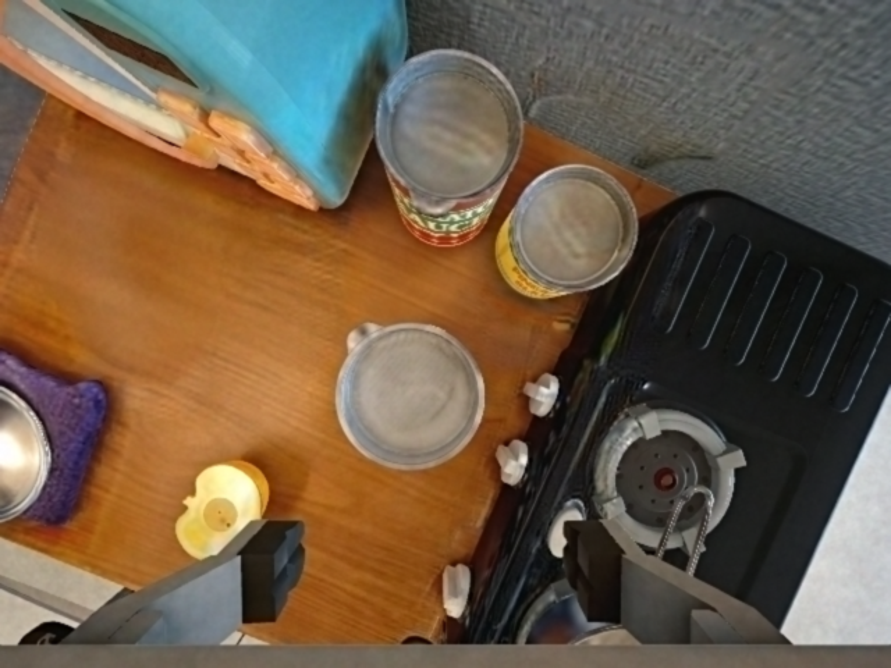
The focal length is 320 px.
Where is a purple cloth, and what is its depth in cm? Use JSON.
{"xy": [74, 407], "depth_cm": 21.0}
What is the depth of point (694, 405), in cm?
19.0
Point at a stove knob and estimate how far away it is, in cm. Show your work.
Position in the image: (514, 466)
Edge pixels: (511, 442), (511, 485)
Apparent size = 485 - 442 = 43 px
Actual size ≈ 2.8 cm
Depth = focal length × actual size / apparent size = 320 × 2.8 / 43 = 20.8 cm
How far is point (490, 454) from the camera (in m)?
0.230
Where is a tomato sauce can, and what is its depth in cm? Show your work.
Position in the image: (426, 118)
Edge pixels: (385, 168), (523, 119)
Apparent size = √((523 - 385)² + (168 - 119)²) = 146 px
Actual size ≈ 6.5 cm
Depth = focal length × actual size / apparent size = 320 × 6.5 / 146 = 14.2 cm
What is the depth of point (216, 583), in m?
0.076
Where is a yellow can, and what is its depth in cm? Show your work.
Position in the image: (533, 245)
Edge pixels: (552, 168), (577, 292)
Apparent size = √((577 - 552)² + (292 - 168)²) = 126 px
Actual size ≈ 6.6 cm
Depth = focal length × actual size / apparent size = 320 × 6.6 / 126 = 16.8 cm
